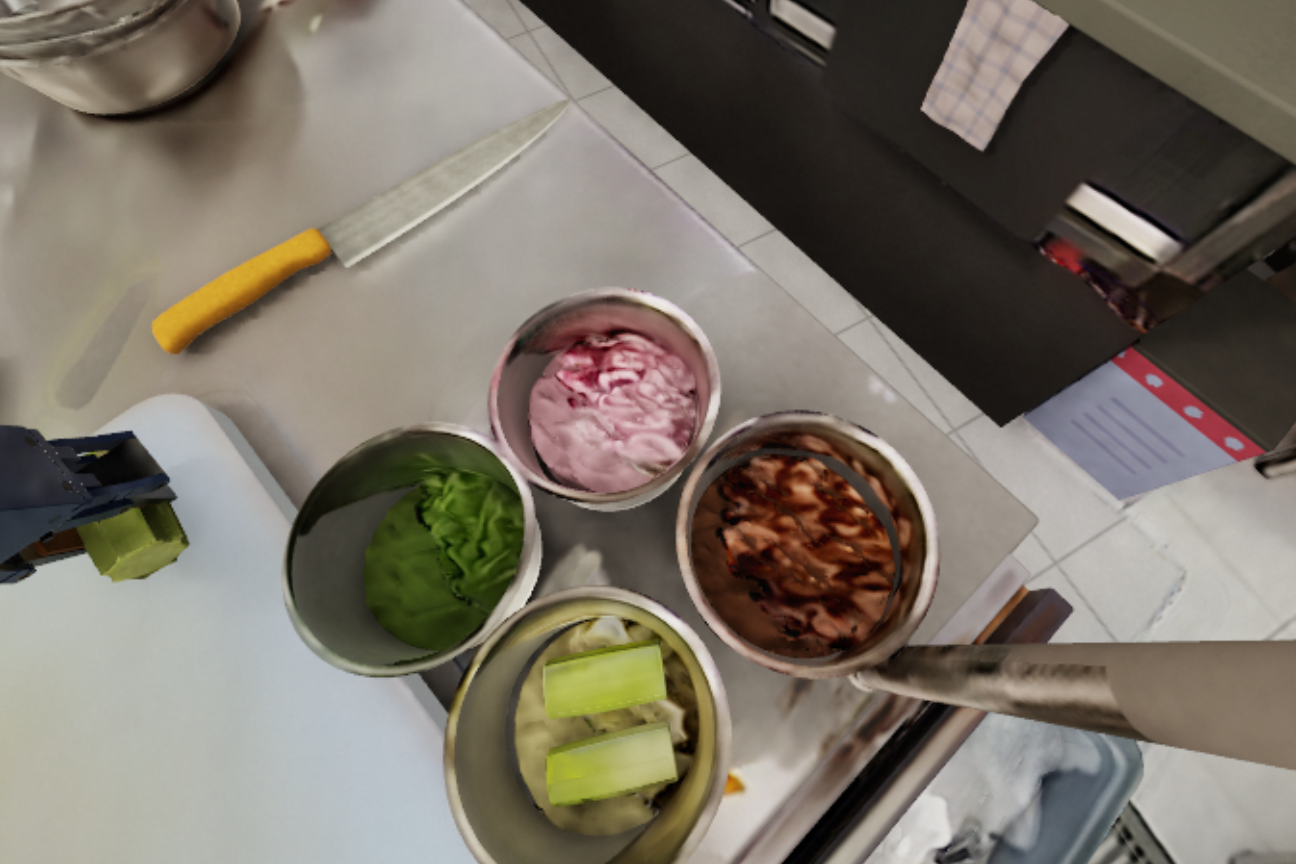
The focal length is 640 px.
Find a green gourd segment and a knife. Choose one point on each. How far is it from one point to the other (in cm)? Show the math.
Green gourd segment: at (149, 547), depth ≈ 34.0 cm
Knife: at (351, 231), depth ≈ 49.5 cm
Offset across the image ≈ 20.3 cm
Depth offset = 49.5 - 34.0 = 15.5 cm
Total distance = sqrt(offset across the image^2 + depth offset^2) = sqrt(20.3^2 + 15.5^2) = 25.5 cm
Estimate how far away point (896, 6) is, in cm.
92.5
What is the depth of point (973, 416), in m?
1.34
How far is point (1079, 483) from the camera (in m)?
1.29
